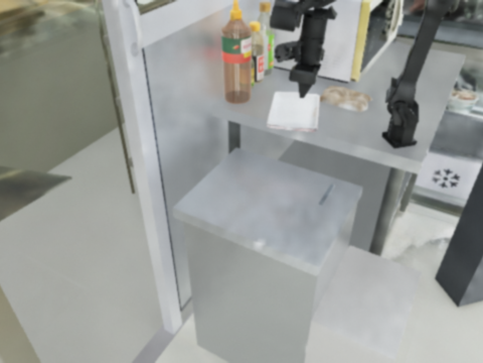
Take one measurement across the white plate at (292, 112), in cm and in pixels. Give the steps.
Real size ≈ 13.5 cm
Edge pixels: (270, 108), (318, 112)
Size in pixels = √((318 − 270)² + (112 − 108)²) = 48 px
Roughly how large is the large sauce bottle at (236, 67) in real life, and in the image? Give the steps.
Real size ≈ 23.4 cm
Edge pixels: (236, 20), (236, 103)
Size in pixels = 103 − 20 = 83 px
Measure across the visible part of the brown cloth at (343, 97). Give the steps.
Real size ≈ 14.1 cm
Edge pixels: (323, 91), (367, 104)
Size in pixels = √((367 − 323)² + (104 − 91)²) = 46 px
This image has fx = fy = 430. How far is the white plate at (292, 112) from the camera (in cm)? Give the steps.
Distance = focal length × real size / size in pixels = 430 × 13.5 / 48 = 120.9 cm
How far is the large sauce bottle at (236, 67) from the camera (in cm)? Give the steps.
Distance = focal length × real size / size in pixels = 430 × 23.4 / 83 = 121.2 cm
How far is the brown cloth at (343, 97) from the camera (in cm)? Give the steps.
Distance = focal length × real size / size in pixels = 430 × 14.1 / 46 = 131.8 cm
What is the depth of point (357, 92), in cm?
128.4
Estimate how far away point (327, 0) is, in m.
0.933
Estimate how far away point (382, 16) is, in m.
1.349
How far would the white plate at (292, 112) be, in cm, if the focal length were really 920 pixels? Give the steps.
Distance = focal length × real size / size in pixels = 920 × 13.5 / 48 = 258.8 cm
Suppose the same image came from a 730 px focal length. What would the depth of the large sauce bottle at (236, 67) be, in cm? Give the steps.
Distance = focal length × real size / size in pixels = 730 × 23.4 / 83 = 205.8 cm
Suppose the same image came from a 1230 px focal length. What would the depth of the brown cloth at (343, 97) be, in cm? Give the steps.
Distance = focal length × real size / size in pixels = 1230 × 14.1 / 46 = 377.0 cm
